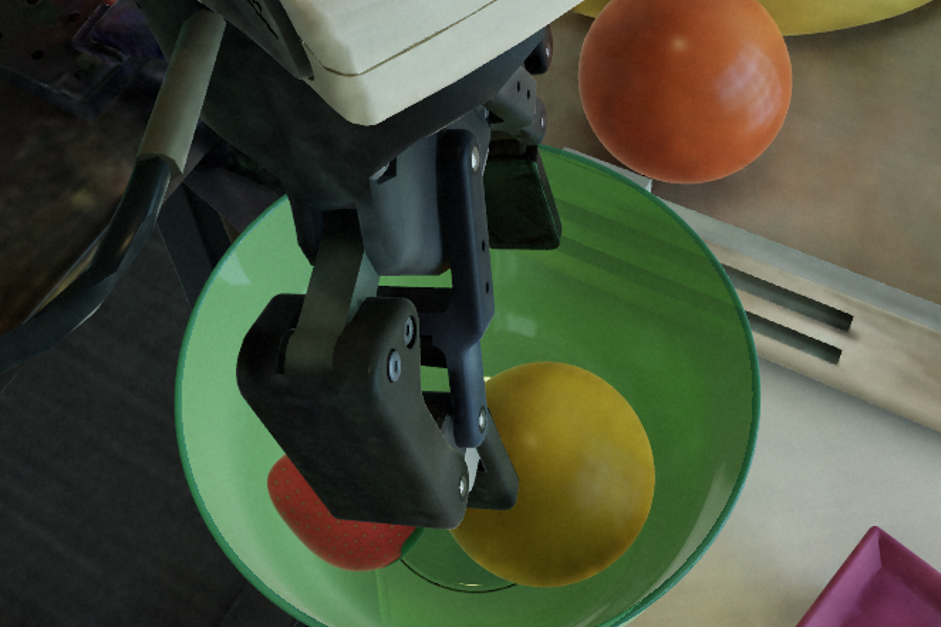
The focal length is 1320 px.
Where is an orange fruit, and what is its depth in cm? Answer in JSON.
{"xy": [663, 110], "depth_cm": 42.6}
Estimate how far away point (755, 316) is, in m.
0.426
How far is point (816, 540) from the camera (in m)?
0.393
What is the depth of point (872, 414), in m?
0.416
